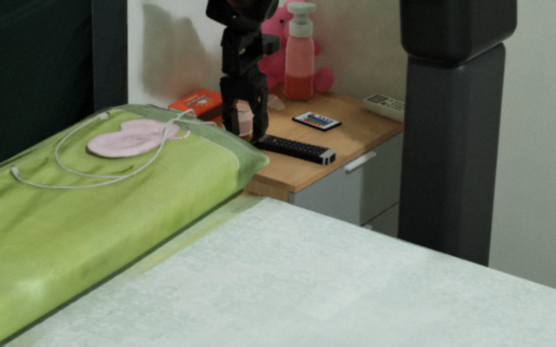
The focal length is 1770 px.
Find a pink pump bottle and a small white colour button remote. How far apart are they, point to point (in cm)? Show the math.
Pink pump bottle: at (300, 51), depth ≈ 391.0 cm
Small white colour button remote: at (317, 121), depth ≈ 383.2 cm
Gap in the image plane ≈ 16.0 cm
Depth gap = 391.0 - 383.2 = 7.8 cm
Distance = √(gap in the image plane² + depth gap²) = √(16.0² + 7.8²) = 17.8 cm
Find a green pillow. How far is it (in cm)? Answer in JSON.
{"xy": [48, 226], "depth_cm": 291.5}
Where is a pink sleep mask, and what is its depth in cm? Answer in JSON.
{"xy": [123, 144], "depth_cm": 317.9}
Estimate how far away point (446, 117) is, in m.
3.37
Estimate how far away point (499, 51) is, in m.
3.42
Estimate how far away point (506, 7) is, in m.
3.37
